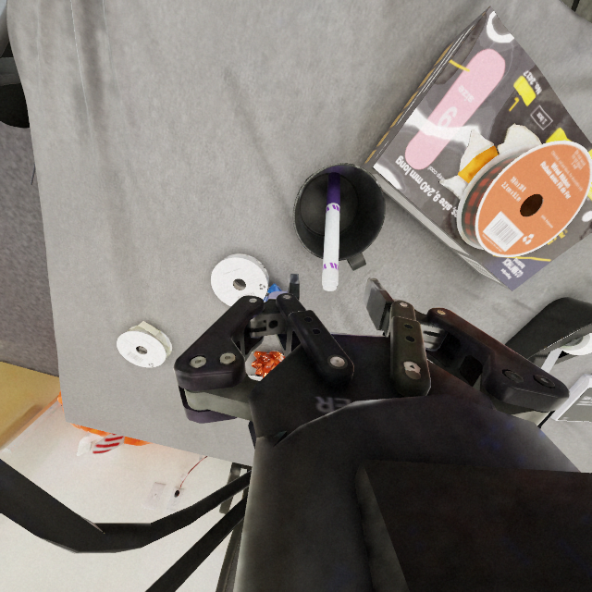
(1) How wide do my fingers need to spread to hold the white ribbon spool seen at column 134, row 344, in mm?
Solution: Around 78 millimeters
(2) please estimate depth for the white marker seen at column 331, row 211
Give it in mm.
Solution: Around 220 millimeters
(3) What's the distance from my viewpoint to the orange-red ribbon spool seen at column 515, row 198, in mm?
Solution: Around 202 millimeters
